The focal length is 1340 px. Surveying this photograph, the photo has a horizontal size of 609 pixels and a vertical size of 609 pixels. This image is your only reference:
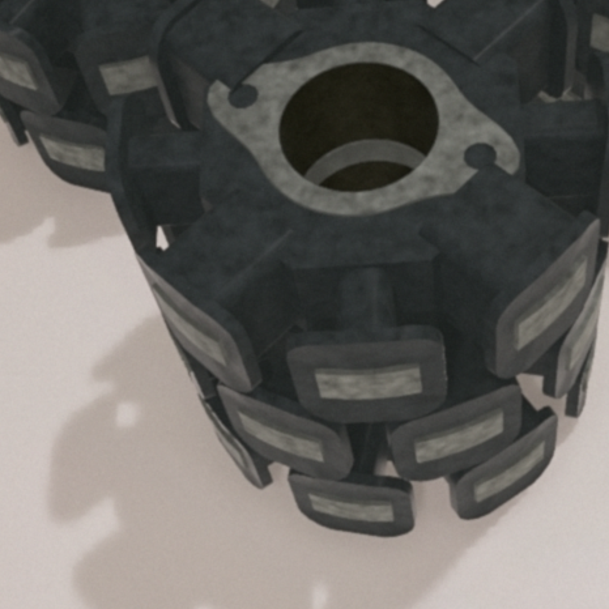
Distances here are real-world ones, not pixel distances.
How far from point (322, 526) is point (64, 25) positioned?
0.11m

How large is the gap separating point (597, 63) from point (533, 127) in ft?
0.04

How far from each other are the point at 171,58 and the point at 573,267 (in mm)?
74

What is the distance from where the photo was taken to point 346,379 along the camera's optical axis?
0.19m

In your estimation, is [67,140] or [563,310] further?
[67,140]

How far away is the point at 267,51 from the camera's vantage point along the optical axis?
0.21 metres

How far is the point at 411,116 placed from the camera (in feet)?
0.72

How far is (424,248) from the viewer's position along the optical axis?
19.5cm

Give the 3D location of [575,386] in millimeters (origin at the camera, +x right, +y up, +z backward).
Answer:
(49, -15, -243)

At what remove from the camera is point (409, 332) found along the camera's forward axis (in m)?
0.18

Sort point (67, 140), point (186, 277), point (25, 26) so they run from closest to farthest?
point (186, 277)
point (25, 26)
point (67, 140)

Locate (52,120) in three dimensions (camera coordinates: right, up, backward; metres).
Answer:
(-0.053, 0.038, -0.282)

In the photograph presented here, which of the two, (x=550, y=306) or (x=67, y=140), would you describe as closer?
(x=550, y=306)

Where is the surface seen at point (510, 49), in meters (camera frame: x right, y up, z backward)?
(0.032, 0.040, -0.212)

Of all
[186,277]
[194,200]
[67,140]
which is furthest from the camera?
[67,140]

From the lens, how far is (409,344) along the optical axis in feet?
0.61

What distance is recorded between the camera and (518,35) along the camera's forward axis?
0.21 m

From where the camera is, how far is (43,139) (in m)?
0.29

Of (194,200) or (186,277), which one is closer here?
(186,277)

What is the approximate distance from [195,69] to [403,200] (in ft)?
0.14

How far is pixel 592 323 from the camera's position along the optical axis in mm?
226

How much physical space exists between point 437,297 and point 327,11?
5.1cm

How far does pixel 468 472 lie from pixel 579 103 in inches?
2.59
